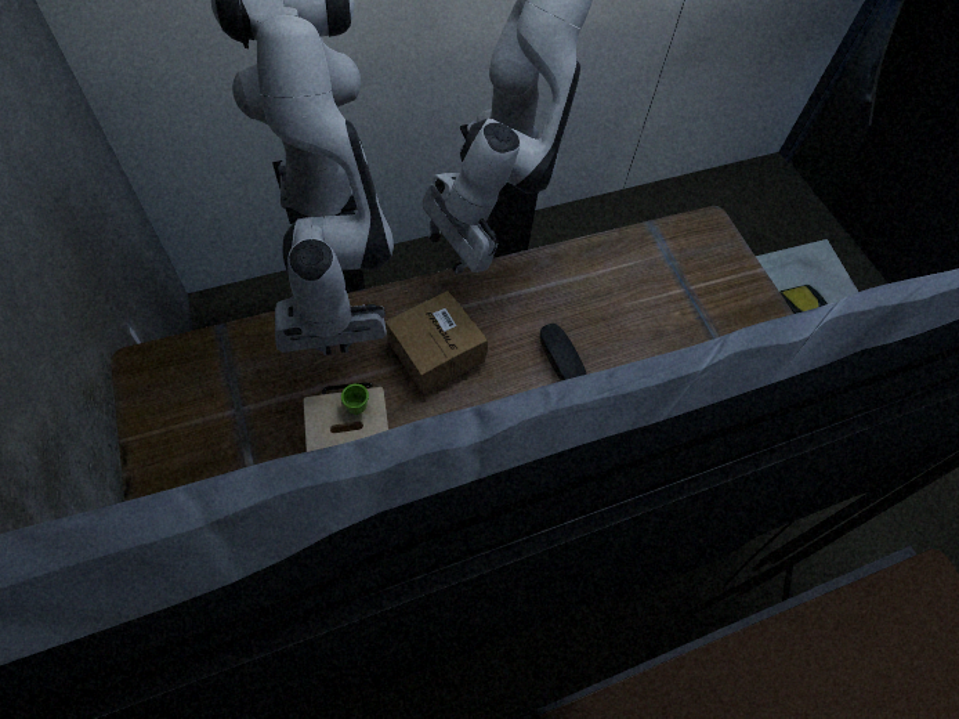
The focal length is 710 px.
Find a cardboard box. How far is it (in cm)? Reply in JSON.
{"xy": [422, 333], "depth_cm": 145.1}
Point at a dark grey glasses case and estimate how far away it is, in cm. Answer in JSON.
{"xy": [565, 354], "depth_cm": 151.3}
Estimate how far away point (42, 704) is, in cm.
50.7
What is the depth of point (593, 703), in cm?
123.0
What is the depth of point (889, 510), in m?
2.353
